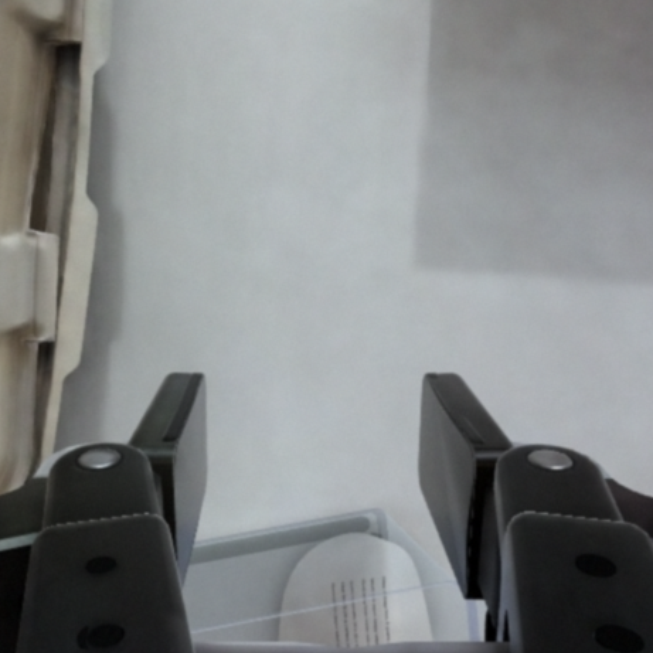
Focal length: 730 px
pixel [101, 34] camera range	7.3 in
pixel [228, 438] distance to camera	10.4 in
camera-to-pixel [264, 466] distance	10.6 in
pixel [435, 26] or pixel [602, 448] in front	pixel [435, 26]
